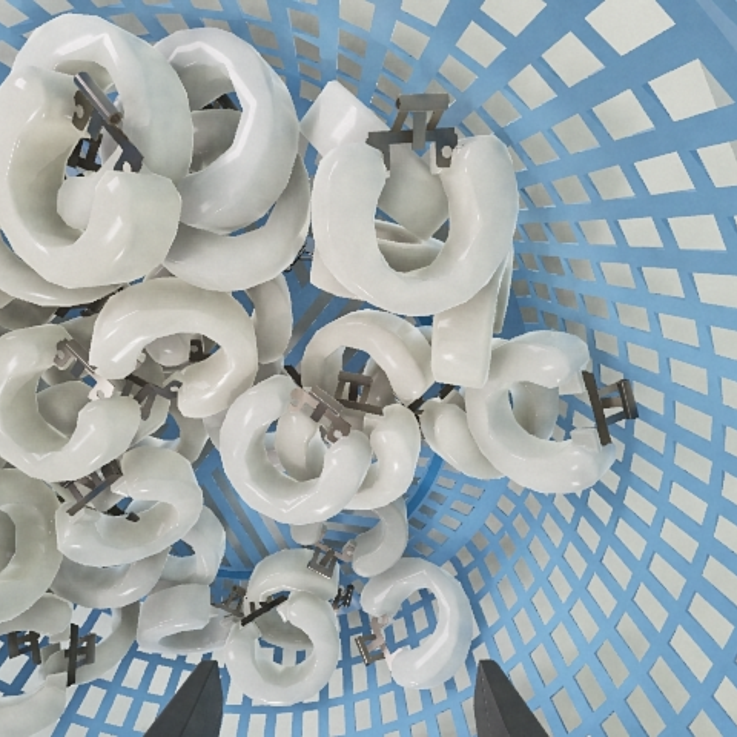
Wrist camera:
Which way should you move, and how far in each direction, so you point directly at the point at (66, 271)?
5.6 centimetres to the left / 7.6 centimetres up

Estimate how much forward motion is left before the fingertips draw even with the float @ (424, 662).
4.5 centimetres

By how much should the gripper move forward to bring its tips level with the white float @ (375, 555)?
7.0 centimetres

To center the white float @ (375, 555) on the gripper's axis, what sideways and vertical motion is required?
0.8 centimetres to the right / 3.4 centimetres down

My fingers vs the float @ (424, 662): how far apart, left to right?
2.4 centimetres to the right

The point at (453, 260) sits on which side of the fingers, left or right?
right

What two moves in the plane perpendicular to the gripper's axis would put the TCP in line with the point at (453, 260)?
2.2 centimetres to the right / 7.7 centimetres up

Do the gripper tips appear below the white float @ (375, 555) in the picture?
yes

